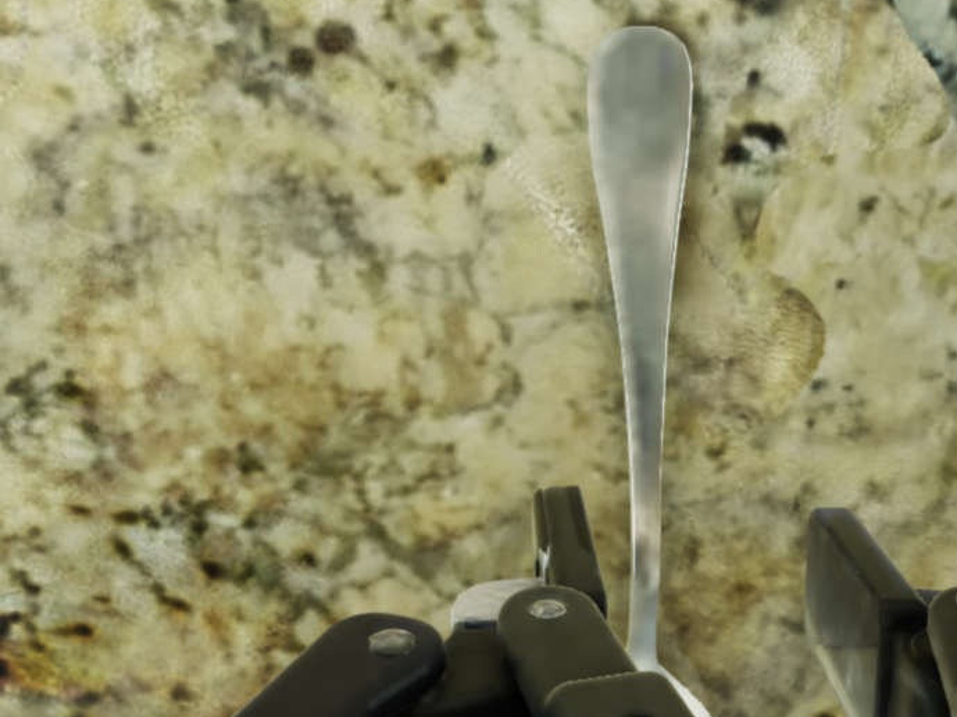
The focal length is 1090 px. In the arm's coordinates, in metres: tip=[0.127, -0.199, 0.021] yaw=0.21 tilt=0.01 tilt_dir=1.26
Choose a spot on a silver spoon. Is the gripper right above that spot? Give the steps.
Silver spoon: pixel (646, 179)
Spot straight below the gripper: (650, 455)
Gap right in the picture ≈ 0.000 m
Gap up in the picture ≈ 0.052 m
Picture right, in the arm's axes = (cos(yaw), sin(yaw)) = (cos(0.21), sin(0.21)) = (0.978, 0.208)
Picture up, in the arm's axes = (-sin(yaw), cos(yaw)) = (-0.208, 0.978)
Move = gap right × picture right + gap up × picture up = 0.000 × (0.978, 0.208) + 0.052 × (-0.208, 0.978) = (-0.011, 0.051) m
Target = tip + move = (0.127, -0.199) + (-0.011, 0.051) = (0.116, -0.148) m
Length of the move = √((-0.011)² + 0.051²) = 0.052 m
Lined up (within 0.02 m)? 0.052 ≥ 0.02, so no
